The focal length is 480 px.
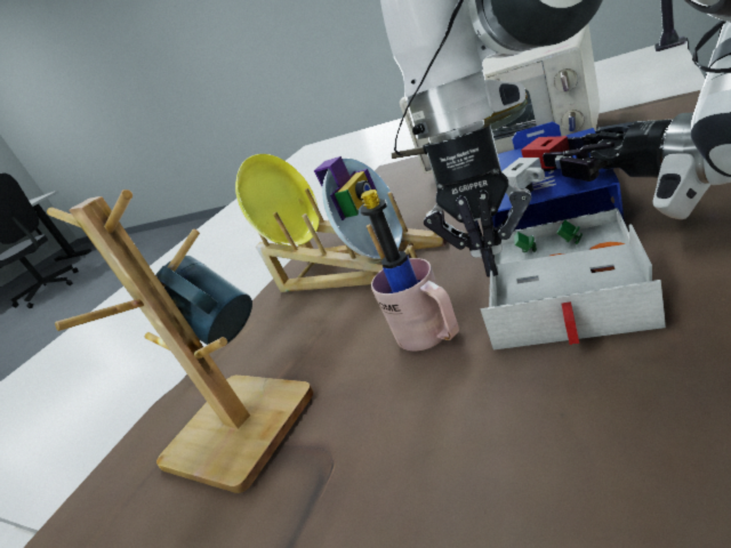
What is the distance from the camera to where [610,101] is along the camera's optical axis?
116.0 cm

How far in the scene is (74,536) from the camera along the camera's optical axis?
0.57 metres

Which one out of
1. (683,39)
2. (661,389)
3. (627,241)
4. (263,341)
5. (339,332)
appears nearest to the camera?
(661,389)

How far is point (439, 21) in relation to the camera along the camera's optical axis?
471mm

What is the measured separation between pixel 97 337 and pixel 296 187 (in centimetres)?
58.9

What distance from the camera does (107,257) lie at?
1.651 feet

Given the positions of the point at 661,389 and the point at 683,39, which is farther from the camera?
the point at 683,39

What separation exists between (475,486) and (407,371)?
7.44 inches

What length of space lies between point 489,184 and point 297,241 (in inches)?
17.47

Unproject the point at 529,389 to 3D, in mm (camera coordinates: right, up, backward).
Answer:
(174, -123, -512)

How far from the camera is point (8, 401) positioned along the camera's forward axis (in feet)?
3.23

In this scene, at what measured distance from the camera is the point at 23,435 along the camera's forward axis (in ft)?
2.75

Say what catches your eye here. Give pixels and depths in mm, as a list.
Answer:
- drawer (544, 324): 545 mm
- pink mug (426, 315): 606 mm
- purple blocky assembly (345, 204): 772 mm
- wooden plate rack (335, 255): 834 mm
- wooden mug tree (237, 456): 571 mm

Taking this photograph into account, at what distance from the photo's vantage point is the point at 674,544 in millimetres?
346

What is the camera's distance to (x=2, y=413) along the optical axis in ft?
3.09

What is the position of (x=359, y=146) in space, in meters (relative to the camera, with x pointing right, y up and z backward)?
(-0.022, 0.456, -1.728)

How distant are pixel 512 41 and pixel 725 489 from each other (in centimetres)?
40.8

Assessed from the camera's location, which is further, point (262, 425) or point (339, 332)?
point (339, 332)
